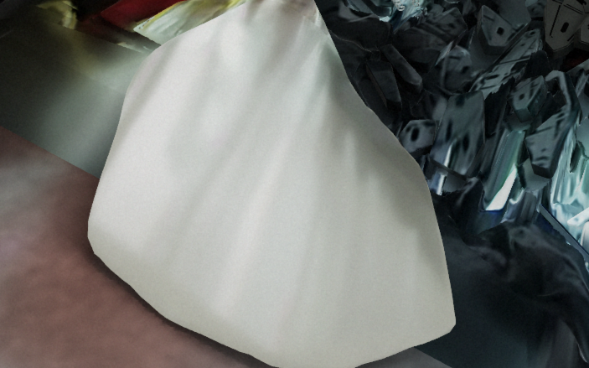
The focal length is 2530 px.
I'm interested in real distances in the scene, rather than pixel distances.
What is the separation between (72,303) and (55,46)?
0.26 metres

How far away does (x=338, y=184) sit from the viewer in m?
1.90

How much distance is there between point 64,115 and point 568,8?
427 mm

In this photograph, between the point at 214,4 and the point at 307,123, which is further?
the point at 214,4

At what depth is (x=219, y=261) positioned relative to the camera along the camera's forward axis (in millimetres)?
1899

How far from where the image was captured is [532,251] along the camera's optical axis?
190.1 centimetres

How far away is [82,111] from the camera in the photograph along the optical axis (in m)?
2.06

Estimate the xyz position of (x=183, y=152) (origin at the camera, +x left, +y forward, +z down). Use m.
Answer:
(0.086, 1.950, -0.024)

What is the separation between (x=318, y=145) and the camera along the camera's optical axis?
192.2 centimetres

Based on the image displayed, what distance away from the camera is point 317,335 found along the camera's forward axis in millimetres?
1856

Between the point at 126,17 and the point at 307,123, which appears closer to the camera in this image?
the point at 307,123

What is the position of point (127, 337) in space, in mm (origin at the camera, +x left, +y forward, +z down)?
(126, 1910, 116)

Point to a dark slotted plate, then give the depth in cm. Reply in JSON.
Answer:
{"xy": [557, 133], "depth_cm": 195.6}

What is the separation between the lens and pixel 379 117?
2021mm

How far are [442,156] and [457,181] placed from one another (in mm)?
24

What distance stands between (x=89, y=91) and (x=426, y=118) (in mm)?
277

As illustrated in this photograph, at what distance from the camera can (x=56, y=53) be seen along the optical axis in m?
2.09
